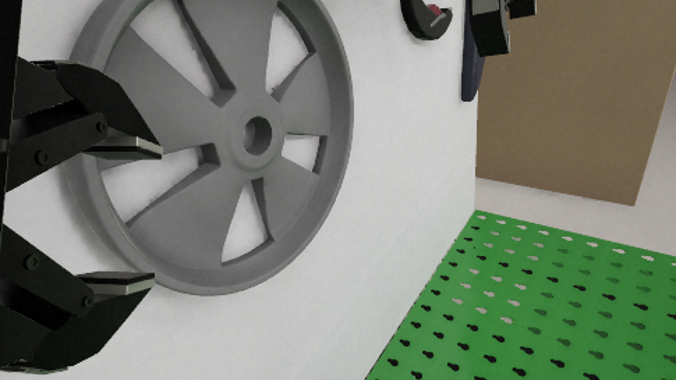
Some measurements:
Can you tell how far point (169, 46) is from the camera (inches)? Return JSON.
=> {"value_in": 11.3}
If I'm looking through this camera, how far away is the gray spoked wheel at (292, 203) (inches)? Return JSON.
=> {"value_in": 16.5}
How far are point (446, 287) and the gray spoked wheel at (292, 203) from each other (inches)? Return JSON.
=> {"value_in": 22.5}
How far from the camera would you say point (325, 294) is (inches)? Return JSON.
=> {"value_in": 21.5}
